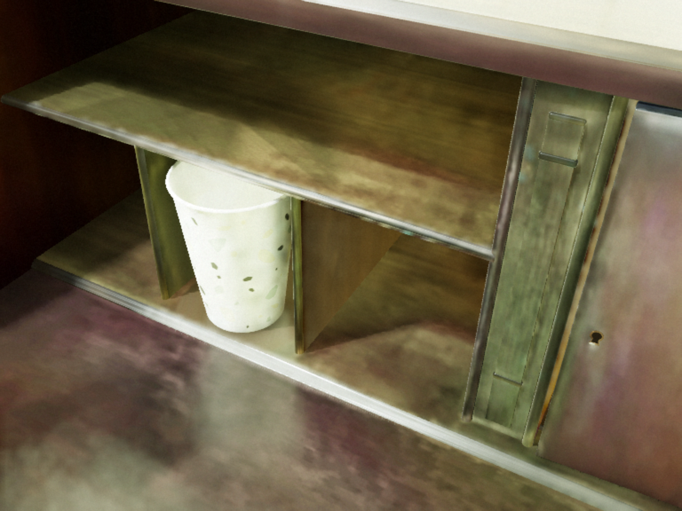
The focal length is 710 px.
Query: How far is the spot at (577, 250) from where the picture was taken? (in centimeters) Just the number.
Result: 34.0
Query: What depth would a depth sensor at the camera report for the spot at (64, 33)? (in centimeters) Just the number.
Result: 52.8
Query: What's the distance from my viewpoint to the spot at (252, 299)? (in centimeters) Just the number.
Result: 48.1
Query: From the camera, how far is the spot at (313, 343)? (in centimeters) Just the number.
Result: 49.6
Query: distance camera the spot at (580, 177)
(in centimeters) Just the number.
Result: 32.2
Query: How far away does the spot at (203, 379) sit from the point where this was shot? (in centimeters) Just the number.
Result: 47.5
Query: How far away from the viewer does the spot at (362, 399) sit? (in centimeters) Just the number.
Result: 45.7
